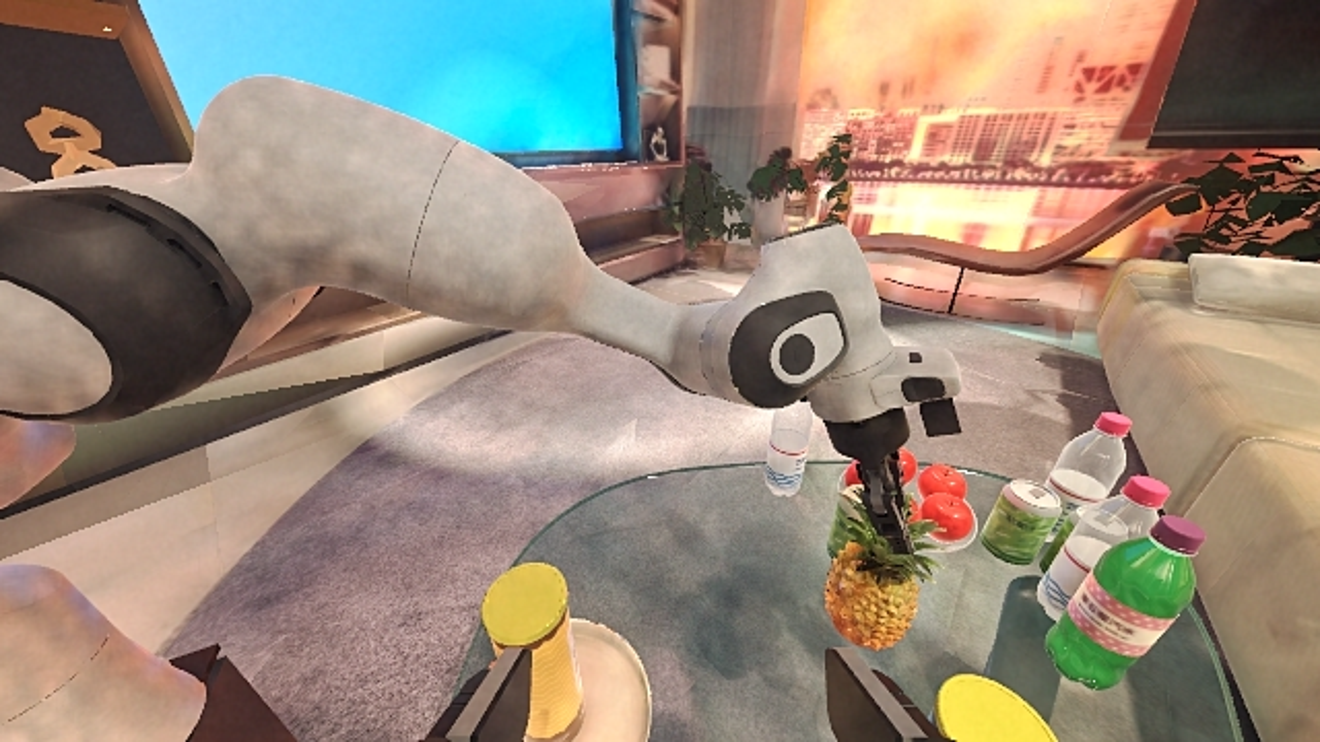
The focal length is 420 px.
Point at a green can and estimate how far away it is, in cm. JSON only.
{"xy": [1009, 534], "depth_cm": 60.5}
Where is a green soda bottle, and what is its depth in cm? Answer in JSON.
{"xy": [1104, 639], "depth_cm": 44.2}
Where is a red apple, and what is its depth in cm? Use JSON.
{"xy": [939, 483], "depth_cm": 68.4}
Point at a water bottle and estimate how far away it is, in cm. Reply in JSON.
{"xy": [784, 446], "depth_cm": 69.2}
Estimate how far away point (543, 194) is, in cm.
26.1
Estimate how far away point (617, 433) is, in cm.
158.2
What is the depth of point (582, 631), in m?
0.53
